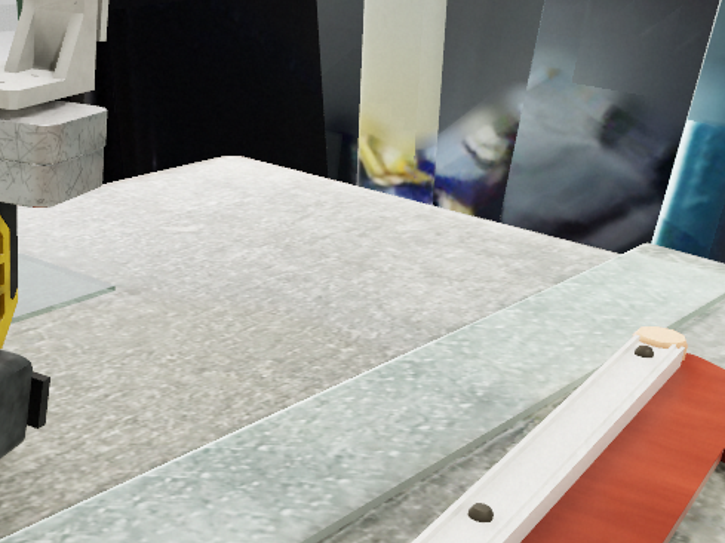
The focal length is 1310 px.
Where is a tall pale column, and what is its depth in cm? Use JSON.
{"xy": [390, 30], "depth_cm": 205.4}
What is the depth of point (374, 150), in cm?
213.9
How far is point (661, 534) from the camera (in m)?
0.444
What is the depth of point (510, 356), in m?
0.606
